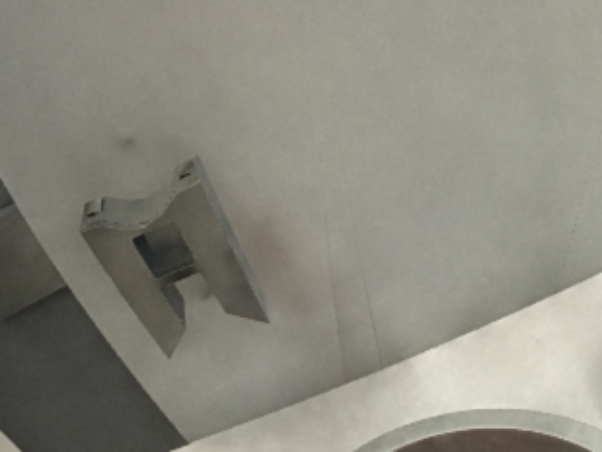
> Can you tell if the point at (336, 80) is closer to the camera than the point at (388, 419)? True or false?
True
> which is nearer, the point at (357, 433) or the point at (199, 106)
point at (199, 106)
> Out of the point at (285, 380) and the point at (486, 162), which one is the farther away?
point at (285, 380)
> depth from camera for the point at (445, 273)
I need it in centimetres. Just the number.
27.9
